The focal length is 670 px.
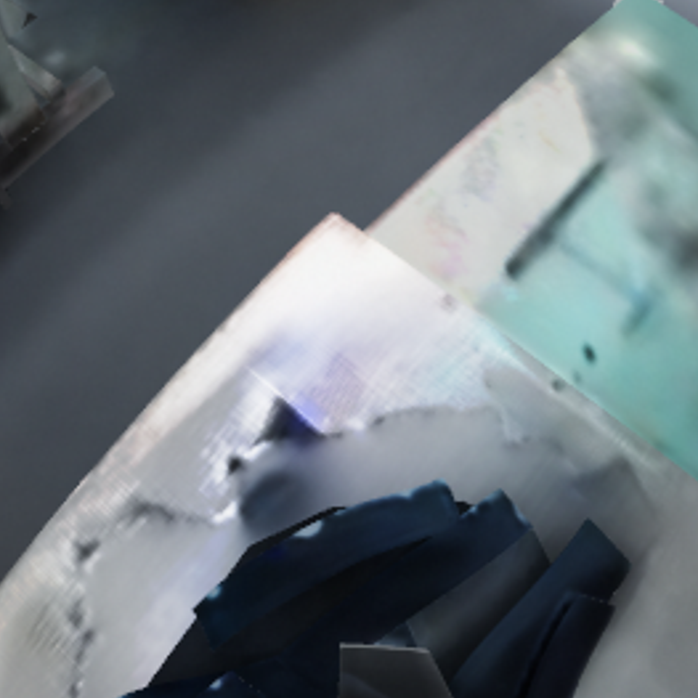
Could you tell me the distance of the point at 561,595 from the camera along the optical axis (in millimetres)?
325

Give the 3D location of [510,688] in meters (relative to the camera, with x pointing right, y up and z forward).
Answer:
(0.079, -0.173, 0.302)

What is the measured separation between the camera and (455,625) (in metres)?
0.330

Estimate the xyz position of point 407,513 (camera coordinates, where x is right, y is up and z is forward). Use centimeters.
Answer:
(3.0, -8.7, 34.4)

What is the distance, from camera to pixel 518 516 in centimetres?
35.0

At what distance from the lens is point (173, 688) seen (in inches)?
11.87

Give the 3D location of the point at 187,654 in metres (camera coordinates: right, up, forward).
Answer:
(-0.092, -0.161, 0.329)

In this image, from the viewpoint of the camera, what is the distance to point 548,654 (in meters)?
0.305

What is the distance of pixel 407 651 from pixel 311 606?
6.6 centimetres

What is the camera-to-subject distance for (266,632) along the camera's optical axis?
330 millimetres

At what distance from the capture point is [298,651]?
322 mm

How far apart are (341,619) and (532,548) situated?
113 mm

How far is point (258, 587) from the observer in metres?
0.324

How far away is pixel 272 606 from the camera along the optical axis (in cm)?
32.2
